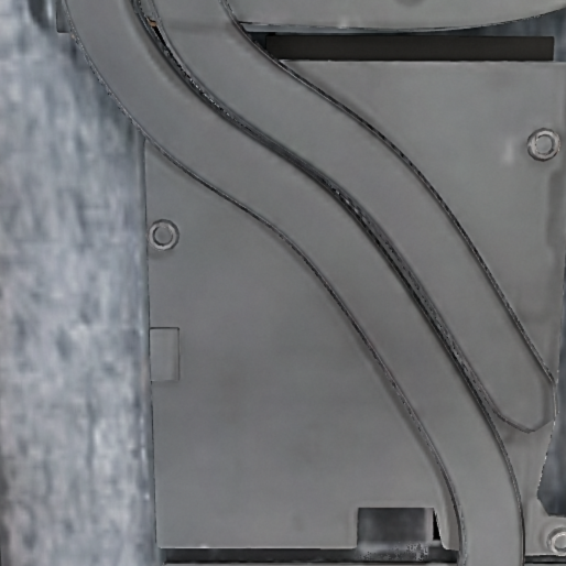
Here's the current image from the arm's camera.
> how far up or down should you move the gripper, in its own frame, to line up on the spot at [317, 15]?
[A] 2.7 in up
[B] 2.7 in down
A
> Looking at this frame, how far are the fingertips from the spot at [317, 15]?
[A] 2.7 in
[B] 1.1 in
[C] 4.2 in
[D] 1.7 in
A
